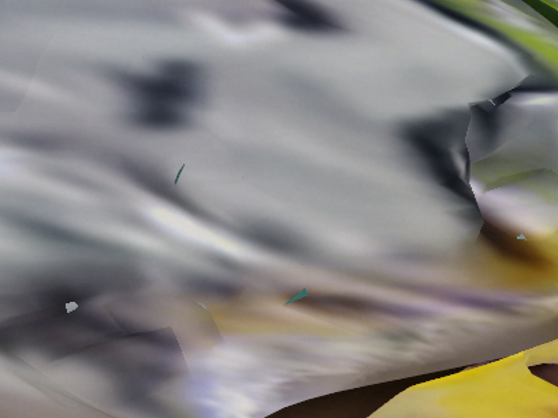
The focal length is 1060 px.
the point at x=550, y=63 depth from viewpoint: 0.276 m
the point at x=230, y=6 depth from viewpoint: 0.258 m
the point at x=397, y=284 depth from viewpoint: 0.259 m
